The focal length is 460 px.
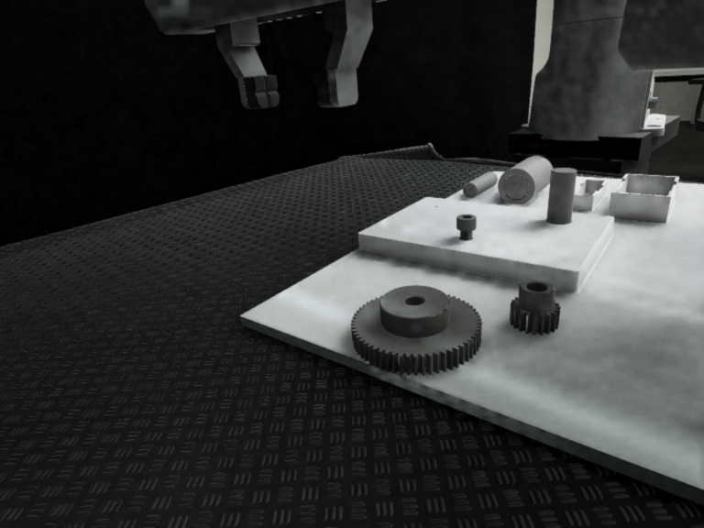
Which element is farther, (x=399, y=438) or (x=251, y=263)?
(x=251, y=263)

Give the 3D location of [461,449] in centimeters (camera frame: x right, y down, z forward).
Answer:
(4.0, 6.8, 16.8)

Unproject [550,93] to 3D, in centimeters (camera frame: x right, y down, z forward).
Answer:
(26.8, -23.0, 61.5)

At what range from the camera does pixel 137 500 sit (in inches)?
6.18

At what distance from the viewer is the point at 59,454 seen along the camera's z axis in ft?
0.590

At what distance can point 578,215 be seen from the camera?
32.9 cm

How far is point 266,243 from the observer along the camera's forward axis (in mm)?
391

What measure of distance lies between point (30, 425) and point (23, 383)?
4.0 cm

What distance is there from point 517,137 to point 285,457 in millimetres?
605

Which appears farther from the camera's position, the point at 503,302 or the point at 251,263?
the point at 251,263

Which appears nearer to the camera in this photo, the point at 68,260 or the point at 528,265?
the point at 528,265

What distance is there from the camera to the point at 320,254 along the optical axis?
0.357 m

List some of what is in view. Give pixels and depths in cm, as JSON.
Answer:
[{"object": "small grey fastener", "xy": [468, 221], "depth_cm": 29.6}, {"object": "small grey gear", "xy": [525, 308], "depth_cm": 22.0}, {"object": "grey peg", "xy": [563, 201], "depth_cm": 31.0}, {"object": "narrow grey cylinder", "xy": [485, 183], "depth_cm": 44.5}, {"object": "thick grey cylinder", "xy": [538, 175], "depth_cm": 40.4}, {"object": "large grey gear", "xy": [431, 342], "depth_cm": 20.3}]

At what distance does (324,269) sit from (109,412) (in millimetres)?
155

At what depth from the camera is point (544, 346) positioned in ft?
0.688

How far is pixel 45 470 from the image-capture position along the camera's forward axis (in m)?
0.172

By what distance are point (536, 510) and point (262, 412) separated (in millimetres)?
111

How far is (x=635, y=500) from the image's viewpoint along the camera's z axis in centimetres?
14.4
